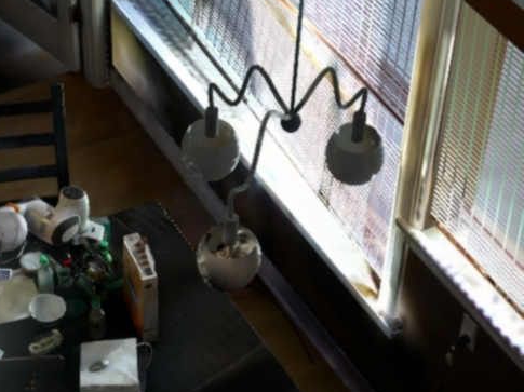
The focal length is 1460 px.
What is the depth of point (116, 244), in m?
4.744
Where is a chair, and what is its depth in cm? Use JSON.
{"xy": [21, 139], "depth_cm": 496.8}
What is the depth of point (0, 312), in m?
4.518
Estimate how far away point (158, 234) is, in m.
4.779
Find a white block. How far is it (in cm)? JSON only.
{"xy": [125, 383], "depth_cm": 422.1}
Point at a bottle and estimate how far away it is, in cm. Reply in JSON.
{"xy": [95, 314], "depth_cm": 437.8}
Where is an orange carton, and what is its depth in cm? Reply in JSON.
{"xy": [134, 286], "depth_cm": 436.5}
